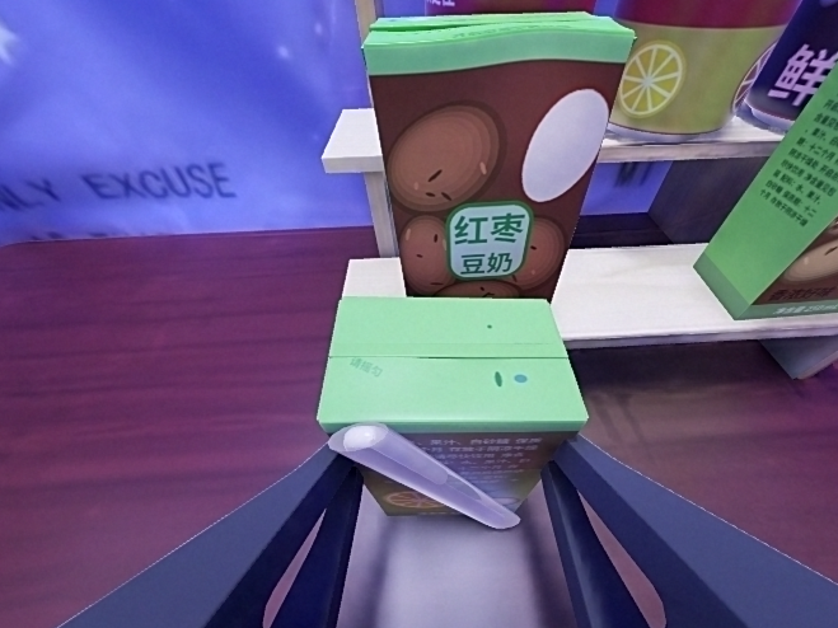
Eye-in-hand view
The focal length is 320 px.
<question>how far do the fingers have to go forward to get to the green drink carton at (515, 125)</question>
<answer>roughly 0.021 m</answer>
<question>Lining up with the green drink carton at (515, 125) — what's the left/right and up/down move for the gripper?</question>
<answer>right 0.017 m, up 0.090 m</answer>
